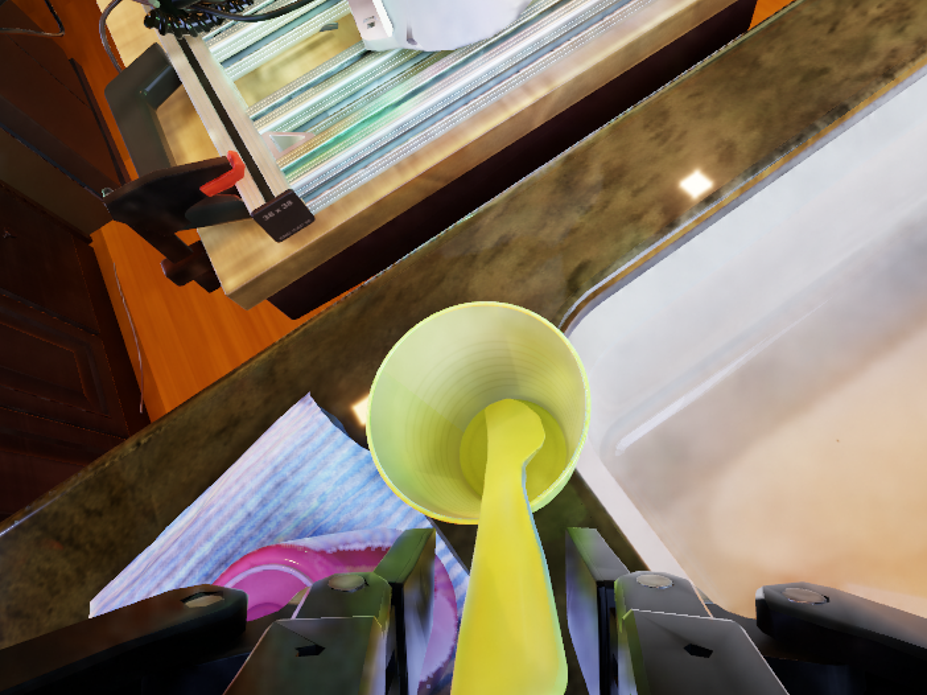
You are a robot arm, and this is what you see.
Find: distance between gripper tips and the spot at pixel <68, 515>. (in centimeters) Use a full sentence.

The gap from the gripper tips to the spot at pixel <68, 515> is around 28.7 cm.

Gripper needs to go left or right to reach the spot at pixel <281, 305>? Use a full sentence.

In this image, the spot at pixel <281, 305> sits on the gripper's left.

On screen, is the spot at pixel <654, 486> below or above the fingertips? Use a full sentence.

The spot at pixel <654, 486> appears above the fingertips in the frame.

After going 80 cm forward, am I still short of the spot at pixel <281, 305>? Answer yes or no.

No.

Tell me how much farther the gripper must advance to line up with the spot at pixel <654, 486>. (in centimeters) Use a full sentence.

For the fingertips to be even with the spot at pixel <654, 486>, the arm must advance 31.1 cm.

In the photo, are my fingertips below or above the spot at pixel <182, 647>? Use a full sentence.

In the photo, the fingertips are above the spot at pixel <182, 647>.

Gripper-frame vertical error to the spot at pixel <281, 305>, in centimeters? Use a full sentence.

For the arm to point straight at the spot at pixel <281, 305>, its up/down shift in the gripper's own frame is 12.8 cm up.

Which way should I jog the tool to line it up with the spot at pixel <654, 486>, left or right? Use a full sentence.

To bring the tool in line with the spot at pixel <654, 486>, nudge it right.

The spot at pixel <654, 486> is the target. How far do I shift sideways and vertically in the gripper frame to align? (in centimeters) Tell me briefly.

Move 13.1 cm right and 3.2 cm down.

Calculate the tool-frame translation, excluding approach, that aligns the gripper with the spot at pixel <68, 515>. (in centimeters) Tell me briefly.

Move the gripper 23.4 cm left and 2.3 cm down.

